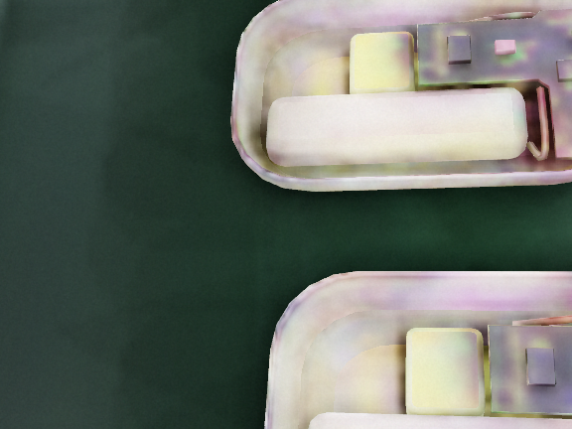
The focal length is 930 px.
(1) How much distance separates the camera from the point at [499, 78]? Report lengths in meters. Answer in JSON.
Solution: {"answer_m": 0.198}
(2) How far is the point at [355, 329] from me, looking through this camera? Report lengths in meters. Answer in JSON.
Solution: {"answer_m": 0.185}
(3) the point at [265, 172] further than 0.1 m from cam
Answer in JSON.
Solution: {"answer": true}
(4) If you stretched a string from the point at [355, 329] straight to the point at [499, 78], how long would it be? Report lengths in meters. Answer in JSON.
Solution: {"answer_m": 0.062}
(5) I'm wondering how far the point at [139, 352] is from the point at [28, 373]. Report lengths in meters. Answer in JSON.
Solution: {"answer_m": 0.024}
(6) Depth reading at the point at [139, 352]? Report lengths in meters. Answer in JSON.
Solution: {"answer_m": 0.193}
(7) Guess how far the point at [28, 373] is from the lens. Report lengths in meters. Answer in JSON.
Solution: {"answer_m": 0.194}
